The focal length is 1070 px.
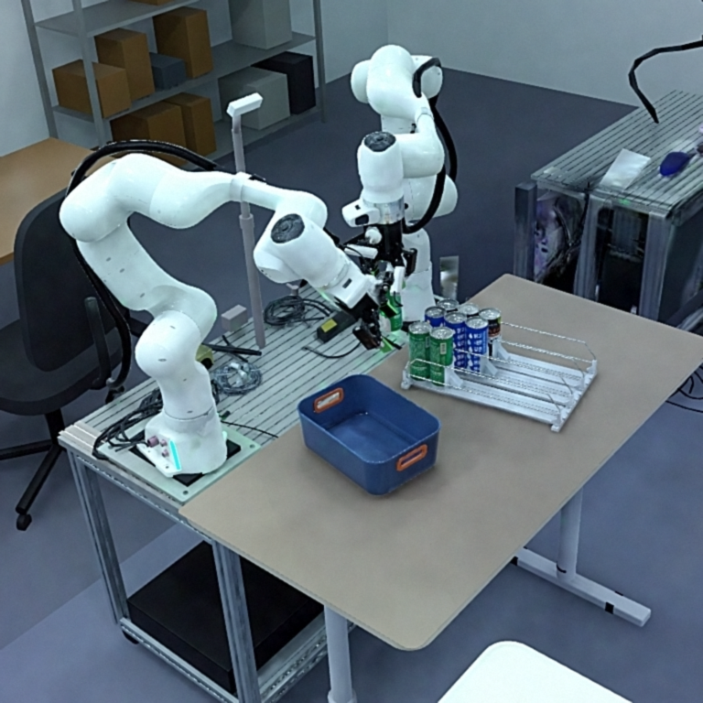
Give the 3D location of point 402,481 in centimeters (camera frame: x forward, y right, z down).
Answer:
(217.6, 10.3, 26.3)

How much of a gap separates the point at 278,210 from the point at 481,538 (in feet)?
2.428

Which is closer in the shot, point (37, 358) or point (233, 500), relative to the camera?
point (233, 500)

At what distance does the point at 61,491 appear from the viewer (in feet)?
11.887

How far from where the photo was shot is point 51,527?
3.469 metres

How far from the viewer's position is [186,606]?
2857 mm

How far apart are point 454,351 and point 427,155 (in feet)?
1.527

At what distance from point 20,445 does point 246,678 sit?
1.466m

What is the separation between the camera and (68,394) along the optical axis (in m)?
3.315

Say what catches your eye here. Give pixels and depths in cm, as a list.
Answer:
- green beverage can (438, 351): 240.7 cm
- blue plastic basket (364, 422): 237.3 cm
- blue beverage can (472, 329): 242.4 cm
- white can dispenser (522, 373): 249.8 cm

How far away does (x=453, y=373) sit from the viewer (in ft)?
8.054

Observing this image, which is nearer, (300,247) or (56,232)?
(300,247)

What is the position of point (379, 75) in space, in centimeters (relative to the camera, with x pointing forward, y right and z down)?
(245.2, 6.4, -63.1)

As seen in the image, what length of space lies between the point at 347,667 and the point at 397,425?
519 mm

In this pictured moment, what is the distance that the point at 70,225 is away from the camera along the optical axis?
208.9 cm

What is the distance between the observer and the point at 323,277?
1994 millimetres

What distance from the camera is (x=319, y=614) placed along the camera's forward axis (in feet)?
9.594

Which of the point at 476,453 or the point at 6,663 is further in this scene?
the point at 6,663
